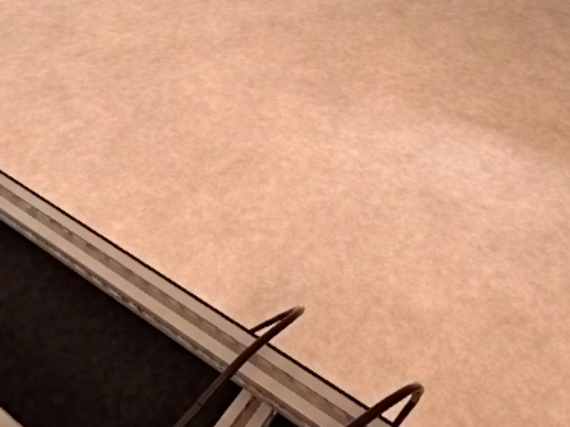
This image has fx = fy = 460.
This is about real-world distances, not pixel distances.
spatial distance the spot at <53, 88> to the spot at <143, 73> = 29 cm.
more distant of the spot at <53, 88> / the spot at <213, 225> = The spot at <53, 88>.
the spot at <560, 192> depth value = 133 cm.
